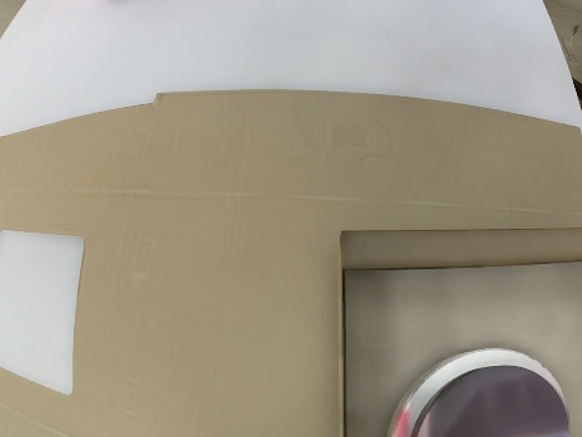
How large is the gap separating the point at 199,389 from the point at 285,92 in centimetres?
17.5

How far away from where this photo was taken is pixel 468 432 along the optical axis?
11.3 cm

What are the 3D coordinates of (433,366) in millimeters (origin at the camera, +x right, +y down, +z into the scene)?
(65, 70, 149)

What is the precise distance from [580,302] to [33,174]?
36.6cm

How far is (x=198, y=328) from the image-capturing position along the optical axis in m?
0.18

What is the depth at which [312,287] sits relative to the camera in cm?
17.6

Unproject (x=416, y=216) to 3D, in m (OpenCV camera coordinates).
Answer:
(0.065, -0.001, 0.179)

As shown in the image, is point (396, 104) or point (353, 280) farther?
point (396, 104)

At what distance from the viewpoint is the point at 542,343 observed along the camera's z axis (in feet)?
0.47

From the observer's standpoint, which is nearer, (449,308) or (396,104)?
(449,308)

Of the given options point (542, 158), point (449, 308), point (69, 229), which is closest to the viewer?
point (449, 308)

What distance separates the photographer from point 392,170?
0.615 ft

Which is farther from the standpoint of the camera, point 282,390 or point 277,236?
point 277,236

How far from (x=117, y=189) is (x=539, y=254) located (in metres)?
0.24

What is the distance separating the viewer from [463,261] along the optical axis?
0.502 ft

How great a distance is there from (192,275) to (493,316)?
156 mm

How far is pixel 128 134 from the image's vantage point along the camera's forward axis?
0.21 meters

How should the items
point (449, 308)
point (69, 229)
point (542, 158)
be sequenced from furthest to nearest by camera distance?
point (69, 229) → point (542, 158) → point (449, 308)

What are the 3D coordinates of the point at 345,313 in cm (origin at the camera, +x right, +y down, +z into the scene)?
(2.6, 4.5, 16.6)

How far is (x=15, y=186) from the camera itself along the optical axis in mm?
222

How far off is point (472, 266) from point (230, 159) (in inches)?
5.66

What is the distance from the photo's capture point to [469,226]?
0.571 ft

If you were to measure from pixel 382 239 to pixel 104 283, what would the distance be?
0.524ft
